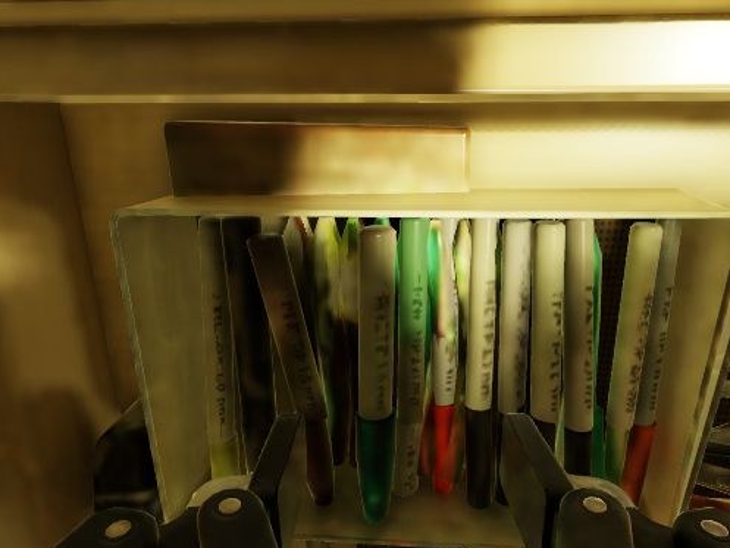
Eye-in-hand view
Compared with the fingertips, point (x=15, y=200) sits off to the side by 0.16 m left.
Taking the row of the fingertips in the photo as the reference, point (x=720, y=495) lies below it.
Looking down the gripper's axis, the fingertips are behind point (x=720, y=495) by 0.10 m.
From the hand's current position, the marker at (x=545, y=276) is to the right.
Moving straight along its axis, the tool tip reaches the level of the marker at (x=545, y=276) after 0.06 m.
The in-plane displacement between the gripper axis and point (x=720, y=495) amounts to 0.17 m right and 0.09 m down.
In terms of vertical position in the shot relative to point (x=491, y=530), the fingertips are further up.
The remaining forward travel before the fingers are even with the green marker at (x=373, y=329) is 0.06 m.
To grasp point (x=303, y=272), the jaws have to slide left.
